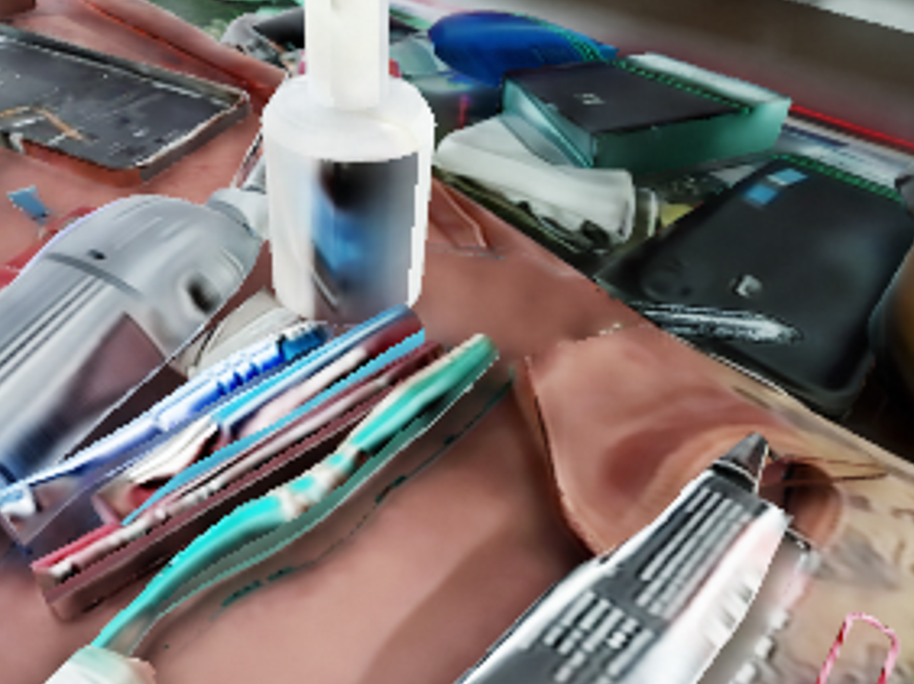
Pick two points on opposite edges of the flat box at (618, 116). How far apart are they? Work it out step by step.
Actual size ≈ 12.5 cm
Edge pixels: (521, 116), (784, 116)
Apparent size = 784 − 521 = 263 px
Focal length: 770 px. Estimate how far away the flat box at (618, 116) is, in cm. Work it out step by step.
Depth = focal length × actual size ÷ apparent size = 770 × 12.5 ÷ 263 = 36.6 cm
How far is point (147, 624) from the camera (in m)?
0.17
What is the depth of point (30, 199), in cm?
29.7
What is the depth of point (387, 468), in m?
0.21
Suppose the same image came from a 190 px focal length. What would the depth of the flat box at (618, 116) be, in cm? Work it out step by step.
Depth = focal length × actual size ÷ apparent size = 190 × 12.5 ÷ 263 = 9.0 cm
